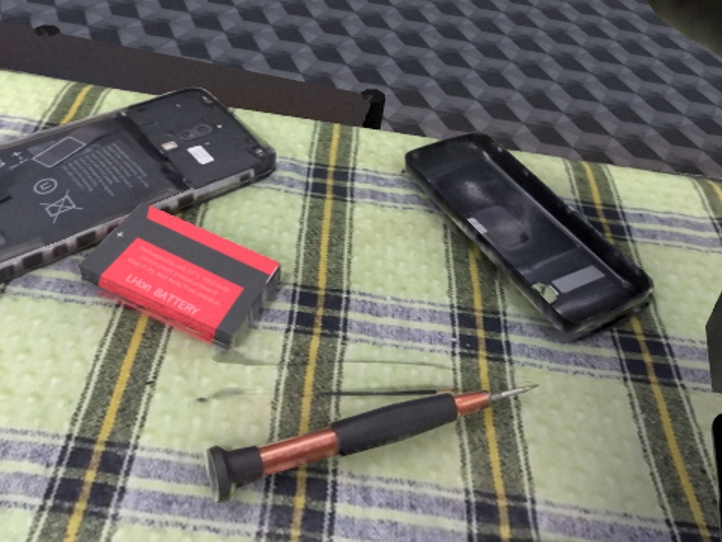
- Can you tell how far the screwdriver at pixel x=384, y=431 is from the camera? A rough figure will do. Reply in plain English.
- That's 10 in.
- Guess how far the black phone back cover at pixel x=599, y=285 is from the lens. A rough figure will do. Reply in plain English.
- Depth: 13 in.
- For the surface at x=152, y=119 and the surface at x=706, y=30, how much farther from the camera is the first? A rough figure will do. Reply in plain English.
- Depth difference is 9 in.
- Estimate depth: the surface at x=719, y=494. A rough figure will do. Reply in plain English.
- 7 in.
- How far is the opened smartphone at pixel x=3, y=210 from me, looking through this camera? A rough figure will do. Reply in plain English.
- I'd estimate 12 in.
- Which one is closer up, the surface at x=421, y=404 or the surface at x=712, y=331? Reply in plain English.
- The surface at x=712, y=331, by the look of it.
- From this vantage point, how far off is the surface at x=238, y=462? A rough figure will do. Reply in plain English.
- It's about 9 in away.
